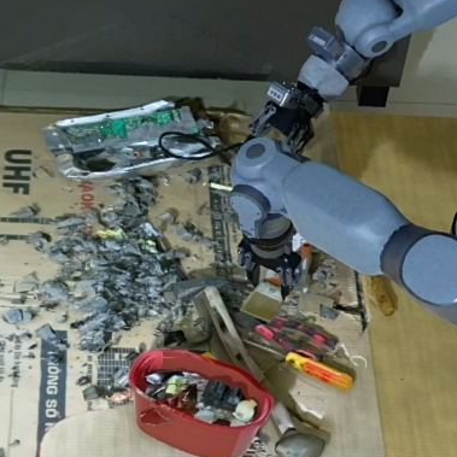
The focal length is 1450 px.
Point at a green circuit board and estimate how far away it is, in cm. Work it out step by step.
Pixel: (110, 130)
Edges: (68, 137), (180, 119)
Size in pixels = √((180 − 68)² + (137 − 119)²) = 113 px
Real size ≈ 20.5 cm
Depth = focal length × real size / size in pixels = 1450 × 20.5 / 113 = 263.1 cm
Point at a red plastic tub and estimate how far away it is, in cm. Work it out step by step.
Pixel: (211, 446)
Edges: (129, 382), (259, 425)
Size in pixels = √((259 − 129)² + (425 − 382)²) = 137 px
Real size ≈ 19.7 cm
Depth = focal length × real size / size in pixels = 1450 × 19.7 / 137 = 208.5 cm
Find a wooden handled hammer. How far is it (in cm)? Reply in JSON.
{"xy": [194, 288], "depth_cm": 231.0}
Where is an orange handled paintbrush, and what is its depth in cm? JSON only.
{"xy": [265, 289], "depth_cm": 219.2}
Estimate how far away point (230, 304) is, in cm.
231.1
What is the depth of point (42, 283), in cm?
234.2
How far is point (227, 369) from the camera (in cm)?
212.1
